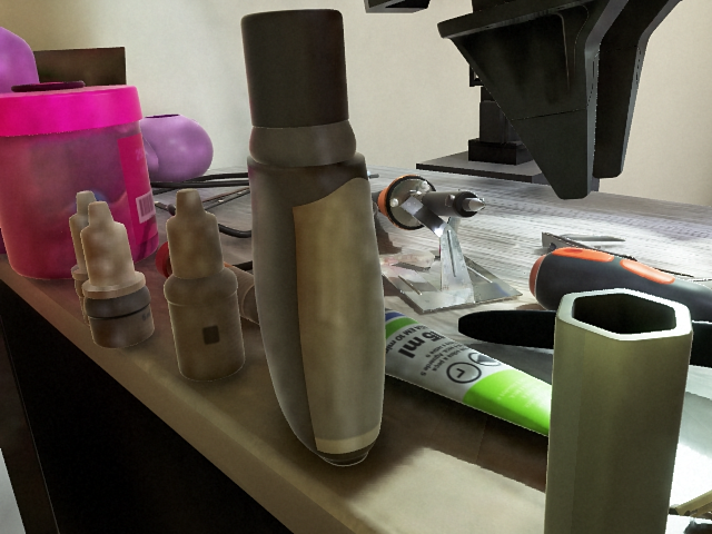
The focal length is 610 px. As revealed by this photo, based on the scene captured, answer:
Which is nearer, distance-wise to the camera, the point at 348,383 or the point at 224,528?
the point at 348,383

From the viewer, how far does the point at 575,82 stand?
0.203m

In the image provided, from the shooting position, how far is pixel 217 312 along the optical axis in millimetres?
223

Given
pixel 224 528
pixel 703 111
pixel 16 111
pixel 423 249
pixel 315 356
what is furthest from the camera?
pixel 703 111

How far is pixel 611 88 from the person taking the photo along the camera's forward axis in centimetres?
24.8

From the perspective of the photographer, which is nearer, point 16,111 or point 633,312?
point 633,312

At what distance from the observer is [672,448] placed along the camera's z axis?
0.104 meters

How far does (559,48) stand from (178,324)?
0.164m

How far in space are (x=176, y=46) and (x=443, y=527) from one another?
611 mm

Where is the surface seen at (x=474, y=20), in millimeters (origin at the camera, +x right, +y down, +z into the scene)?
(38, -79, 197)

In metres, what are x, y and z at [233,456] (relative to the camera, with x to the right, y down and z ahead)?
(-0.041, 0.064, 0.205)

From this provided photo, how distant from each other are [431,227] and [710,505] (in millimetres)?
182

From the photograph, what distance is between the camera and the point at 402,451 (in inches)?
7.28

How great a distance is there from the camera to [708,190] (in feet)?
6.323

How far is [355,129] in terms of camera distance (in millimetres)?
843

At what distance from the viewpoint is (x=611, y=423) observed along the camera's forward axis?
10.2 cm

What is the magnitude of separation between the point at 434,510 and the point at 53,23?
0.574 metres
